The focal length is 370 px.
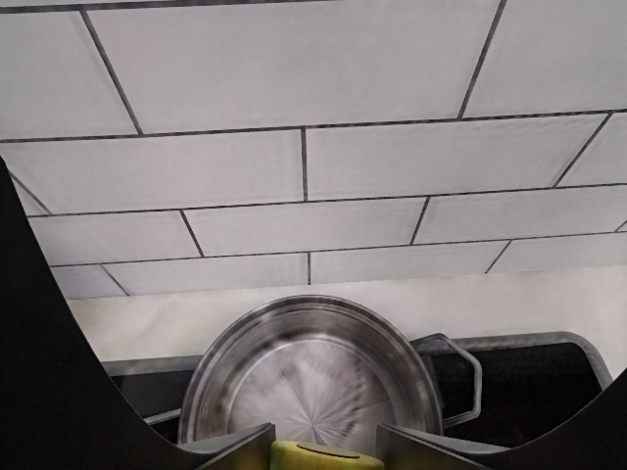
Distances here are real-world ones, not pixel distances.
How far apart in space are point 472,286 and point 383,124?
12.7 cm

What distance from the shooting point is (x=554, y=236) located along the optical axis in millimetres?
180

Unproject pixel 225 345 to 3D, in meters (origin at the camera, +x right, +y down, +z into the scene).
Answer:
(-0.037, 0.047, 0.158)

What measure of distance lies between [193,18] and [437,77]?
0.216 ft

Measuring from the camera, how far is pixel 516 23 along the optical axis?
93 mm

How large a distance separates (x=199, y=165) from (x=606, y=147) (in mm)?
143

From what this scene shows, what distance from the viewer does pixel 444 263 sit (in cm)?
19.7

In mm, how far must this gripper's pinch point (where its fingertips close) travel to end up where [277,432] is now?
58

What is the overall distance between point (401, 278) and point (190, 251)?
4.46 inches

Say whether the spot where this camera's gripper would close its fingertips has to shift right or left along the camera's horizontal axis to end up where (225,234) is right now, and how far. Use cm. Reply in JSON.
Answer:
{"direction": "left", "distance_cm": 4.1}

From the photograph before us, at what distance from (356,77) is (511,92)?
0.048 metres

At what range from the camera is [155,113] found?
0.108 metres

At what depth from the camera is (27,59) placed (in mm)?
93

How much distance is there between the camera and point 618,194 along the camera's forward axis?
0.510 feet

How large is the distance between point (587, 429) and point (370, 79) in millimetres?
94

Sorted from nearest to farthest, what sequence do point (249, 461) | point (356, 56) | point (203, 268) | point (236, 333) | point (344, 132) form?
point (249, 461) → point (356, 56) → point (344, 132) → point (236, 333) → point (203, 268)

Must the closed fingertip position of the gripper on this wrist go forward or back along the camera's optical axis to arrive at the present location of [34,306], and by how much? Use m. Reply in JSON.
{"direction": "back", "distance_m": 0.092}

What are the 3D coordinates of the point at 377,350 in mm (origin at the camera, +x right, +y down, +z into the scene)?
(30, 54, 173)

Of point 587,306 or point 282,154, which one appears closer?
point 282,154

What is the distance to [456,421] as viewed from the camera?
142 millimetres

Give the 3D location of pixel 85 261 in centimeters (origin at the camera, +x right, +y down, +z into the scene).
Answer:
(-10.6, 1.3, 17.3)

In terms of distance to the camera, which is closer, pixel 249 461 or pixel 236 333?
pixel 249 461

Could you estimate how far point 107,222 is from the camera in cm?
15.0

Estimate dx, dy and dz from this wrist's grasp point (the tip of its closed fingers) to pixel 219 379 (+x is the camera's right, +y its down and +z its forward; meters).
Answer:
(-0.044, 0.002, 0.050)

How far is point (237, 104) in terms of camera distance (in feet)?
0.353

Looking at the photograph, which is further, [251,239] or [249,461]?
[251,239]

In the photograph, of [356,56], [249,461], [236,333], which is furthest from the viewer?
[236,333]
